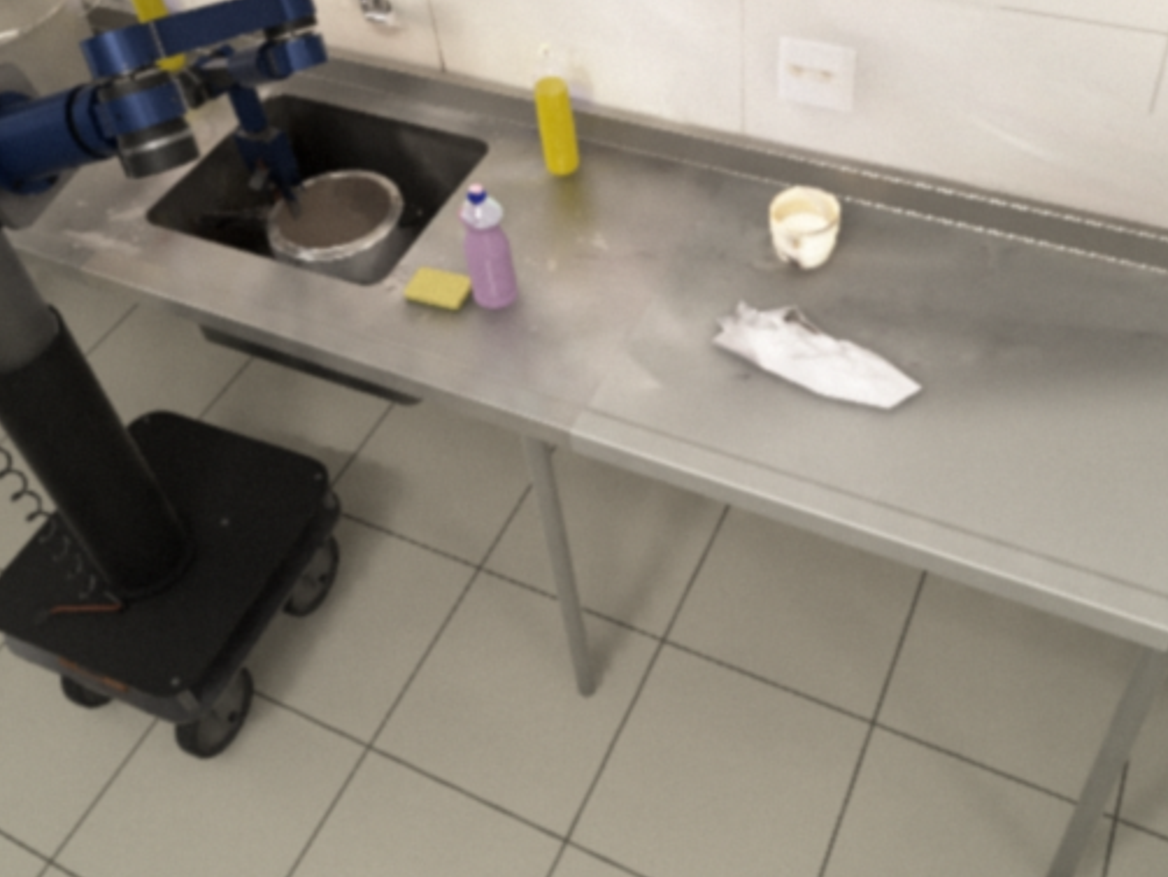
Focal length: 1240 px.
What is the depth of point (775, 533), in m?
2.62
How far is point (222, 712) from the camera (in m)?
2.31
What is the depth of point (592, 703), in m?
2.39
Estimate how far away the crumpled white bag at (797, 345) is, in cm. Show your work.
Real span: about 27.9 cm
Edge pixels: (733, 315), (906, 397)
Span in the image = sqrt((906 - 733)^2 + (397 - 315)^2) = 191 px
Distance = focal length * real span / span in the image = 1240 * 27.9 / 191 = 181.1 cm
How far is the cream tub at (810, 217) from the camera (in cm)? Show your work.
Real span: about 12.6 cm
Edge pixels: (805, 186), (805, 266)
Span in the image = 266 - 186 = 80 px
Distance = focal length * real span / span in the image = 1240 * 12.6 / 80 = 195.3 cm
